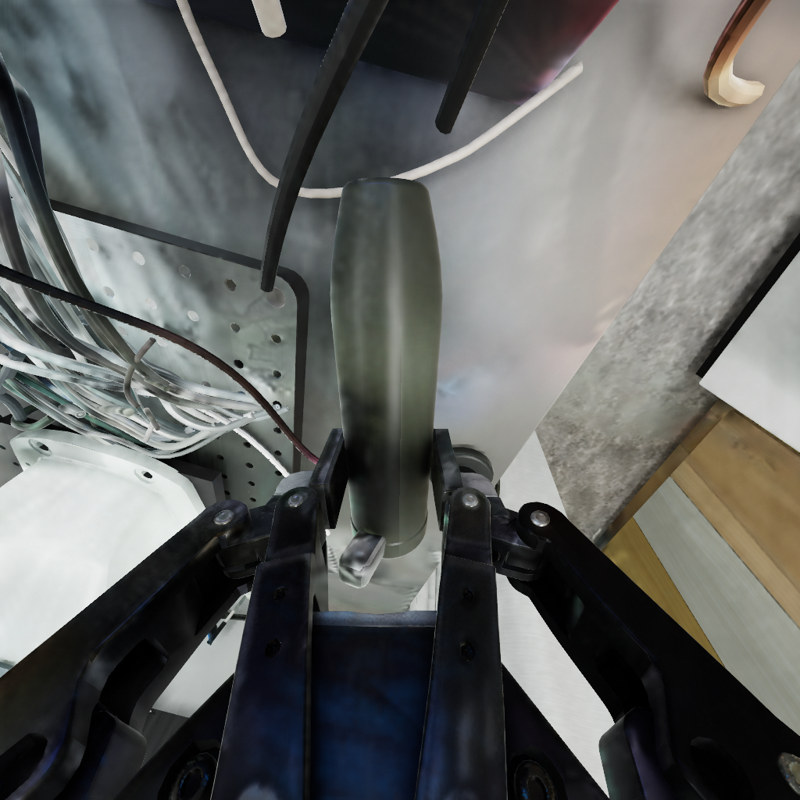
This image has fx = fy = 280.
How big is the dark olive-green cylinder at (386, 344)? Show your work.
Actual size ≈ 14.4 cm
Endpoints: (386, 177), (386, 559)
Size in the image = 559 − 177 = 382 px
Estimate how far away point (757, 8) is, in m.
0.074
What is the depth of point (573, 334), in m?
0.160
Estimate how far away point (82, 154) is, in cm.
14.3
